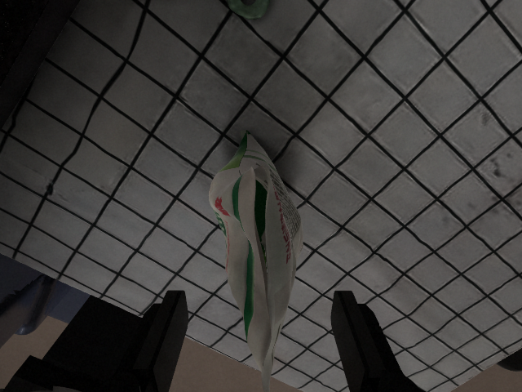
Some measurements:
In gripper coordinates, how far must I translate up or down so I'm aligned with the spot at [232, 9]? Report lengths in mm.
136 up
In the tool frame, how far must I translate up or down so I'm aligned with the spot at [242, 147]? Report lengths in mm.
42 up
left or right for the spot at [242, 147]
left
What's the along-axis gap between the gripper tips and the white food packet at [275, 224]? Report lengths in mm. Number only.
10
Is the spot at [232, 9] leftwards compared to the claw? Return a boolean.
True
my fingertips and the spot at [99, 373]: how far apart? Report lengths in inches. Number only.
15.4
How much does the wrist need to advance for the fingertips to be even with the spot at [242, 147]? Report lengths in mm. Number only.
120
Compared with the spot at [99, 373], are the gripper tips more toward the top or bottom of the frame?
Top
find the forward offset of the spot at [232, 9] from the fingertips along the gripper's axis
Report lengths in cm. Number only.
13.6
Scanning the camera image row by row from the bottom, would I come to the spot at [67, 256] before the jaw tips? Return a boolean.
False
